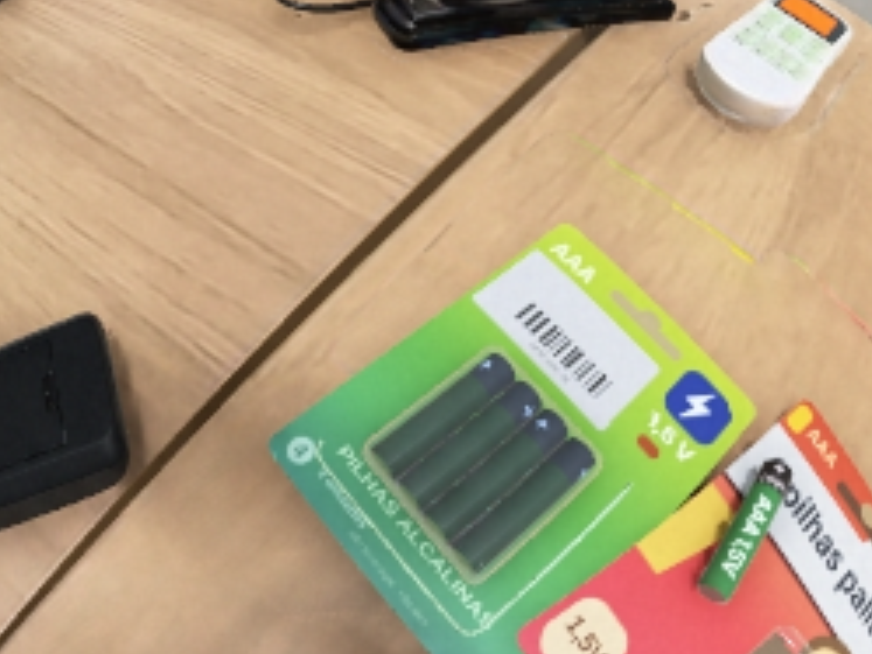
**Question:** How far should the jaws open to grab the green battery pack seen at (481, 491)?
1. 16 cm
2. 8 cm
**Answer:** 2

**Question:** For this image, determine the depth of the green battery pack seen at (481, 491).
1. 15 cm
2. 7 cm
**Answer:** 1

